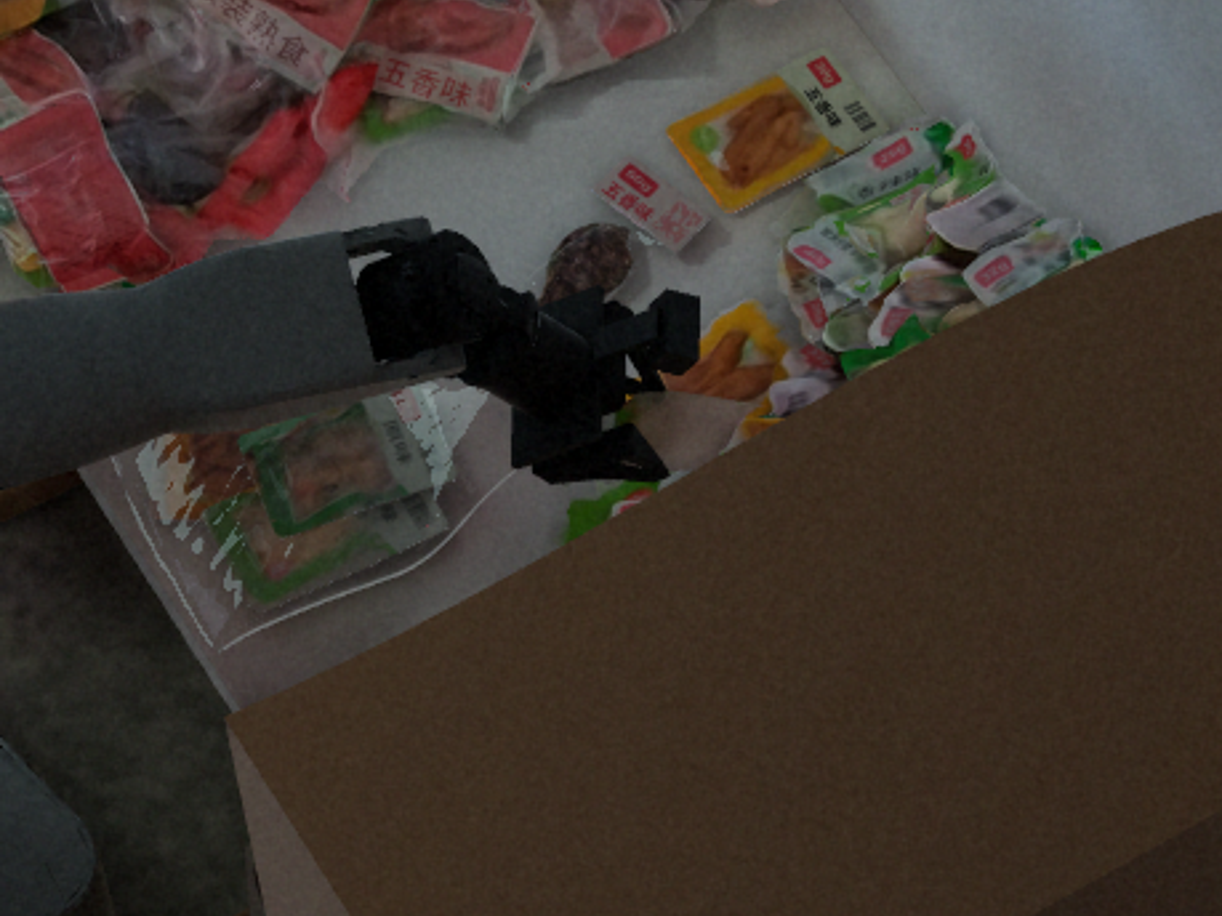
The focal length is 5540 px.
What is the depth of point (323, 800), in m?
2.61
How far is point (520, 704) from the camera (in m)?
2.63
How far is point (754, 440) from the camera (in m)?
2.71
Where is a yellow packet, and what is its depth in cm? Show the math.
Position in the image: (773, 118)
Endpoints: (695, 172), (859, 86)
Span in the image = sqrt((859 - 695)^2 + (172 - 86)^2) = 185 px
Actual span ≈ 12.8 cm
Distance = focal length * actual span / span in the image = 5540 * 12.8 / 185 = 383.3 cm
